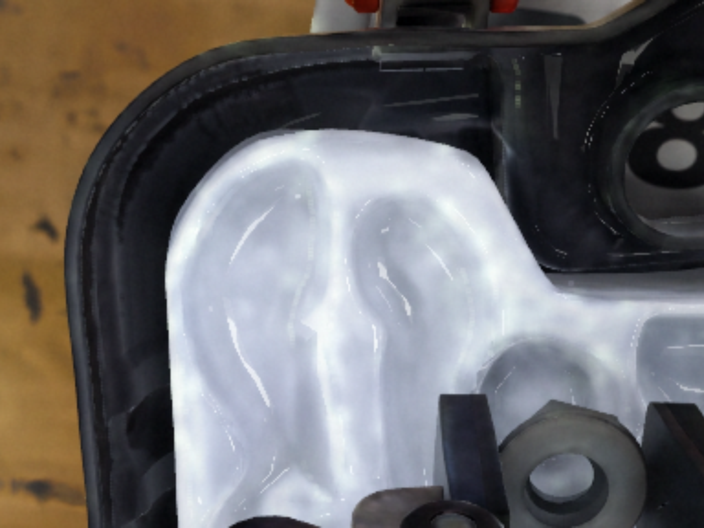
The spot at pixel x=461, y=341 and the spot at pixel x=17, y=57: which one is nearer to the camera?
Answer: the spot at pixel x=461, y=341
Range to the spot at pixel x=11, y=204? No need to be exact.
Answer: approximately 34 cm
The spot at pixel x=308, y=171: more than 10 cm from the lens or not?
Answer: yep
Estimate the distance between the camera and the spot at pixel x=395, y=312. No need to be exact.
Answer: approximately 19 cm
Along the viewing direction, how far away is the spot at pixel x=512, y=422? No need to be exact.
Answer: approximately 19 cm
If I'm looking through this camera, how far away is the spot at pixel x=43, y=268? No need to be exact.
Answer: approximately 34 cm
